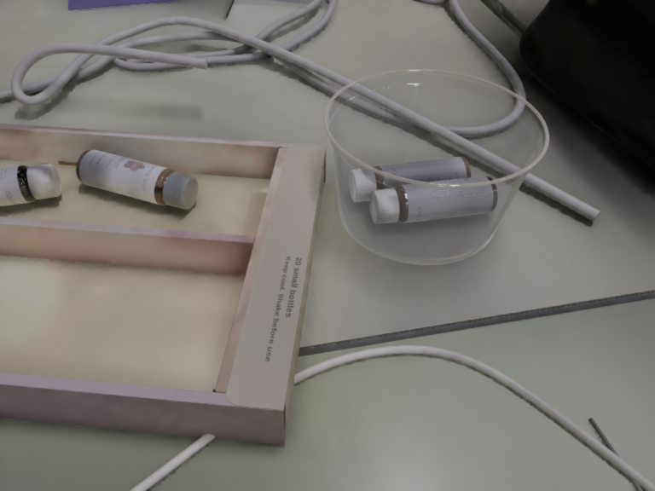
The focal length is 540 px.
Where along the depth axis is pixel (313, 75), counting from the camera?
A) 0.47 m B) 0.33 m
A)
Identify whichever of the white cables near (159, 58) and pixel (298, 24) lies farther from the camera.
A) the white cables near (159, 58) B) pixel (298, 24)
B)
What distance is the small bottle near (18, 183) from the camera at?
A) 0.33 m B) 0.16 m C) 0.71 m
A)
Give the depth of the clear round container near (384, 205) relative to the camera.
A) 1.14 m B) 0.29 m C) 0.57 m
B)
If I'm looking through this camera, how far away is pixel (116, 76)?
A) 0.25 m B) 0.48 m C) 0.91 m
B)
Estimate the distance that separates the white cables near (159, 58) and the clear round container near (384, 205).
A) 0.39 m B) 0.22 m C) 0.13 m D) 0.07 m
B)
